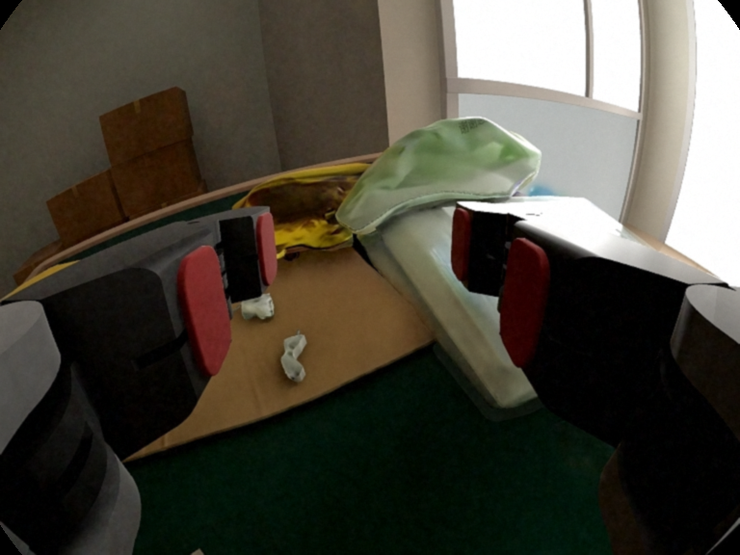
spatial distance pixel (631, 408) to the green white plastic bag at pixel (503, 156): 15.4 inches
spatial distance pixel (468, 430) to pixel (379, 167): 11.2 inches
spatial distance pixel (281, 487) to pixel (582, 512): 6.1 inches
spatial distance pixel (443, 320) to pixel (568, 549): 6.3 inches
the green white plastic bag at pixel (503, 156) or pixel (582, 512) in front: pixel (582, 512)
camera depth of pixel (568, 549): 3.2 inches
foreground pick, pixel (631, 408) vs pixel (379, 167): pixel (631, 408)
